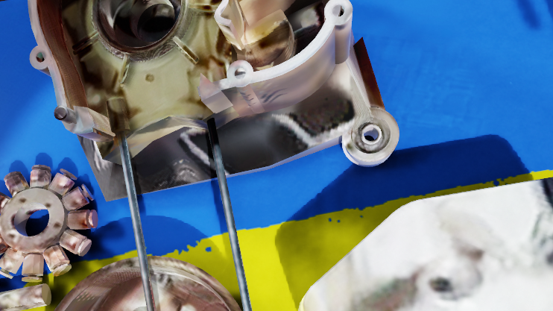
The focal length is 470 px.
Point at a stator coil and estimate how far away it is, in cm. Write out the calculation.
Pixel: (67, 217)
Endpoints: (0, 259), (71, 187)
Apparent size = √((71 − 0)² + (259 − 187)²) = 101 px
Real size ≈ 7.2 cm
Distance from the camera = focal length × real size ÷ apparent size = 470 × 7.2 ÷ 101 = 33.5 cm
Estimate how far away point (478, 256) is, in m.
0.294
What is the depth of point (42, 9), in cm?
28.7
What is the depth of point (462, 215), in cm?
30.2
